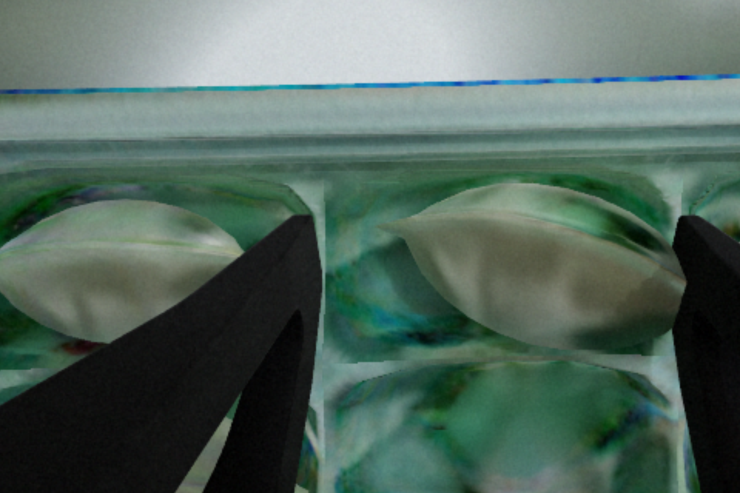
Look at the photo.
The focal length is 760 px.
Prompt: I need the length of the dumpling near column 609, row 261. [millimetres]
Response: 47

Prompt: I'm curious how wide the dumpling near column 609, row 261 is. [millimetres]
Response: 26

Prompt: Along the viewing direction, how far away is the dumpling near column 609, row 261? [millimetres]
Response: 112

